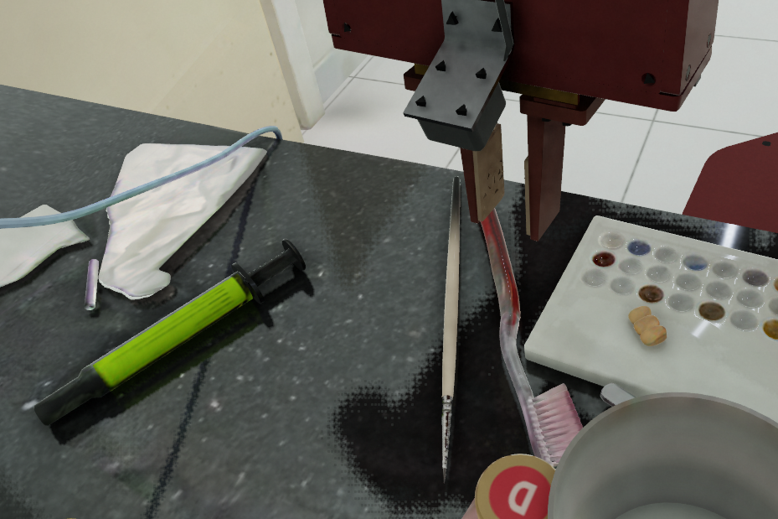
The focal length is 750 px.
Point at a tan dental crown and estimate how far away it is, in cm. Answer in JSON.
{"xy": [646, 327], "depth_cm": 32.7}
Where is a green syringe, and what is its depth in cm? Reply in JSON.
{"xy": [145, 352], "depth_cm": 36.0}
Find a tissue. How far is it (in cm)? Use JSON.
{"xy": [7, 248], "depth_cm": 45.2}
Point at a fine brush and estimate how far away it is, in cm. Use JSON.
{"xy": [450, 276], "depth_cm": 37.9}
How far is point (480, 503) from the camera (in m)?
0.225
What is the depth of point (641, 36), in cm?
23.4
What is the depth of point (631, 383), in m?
0.313
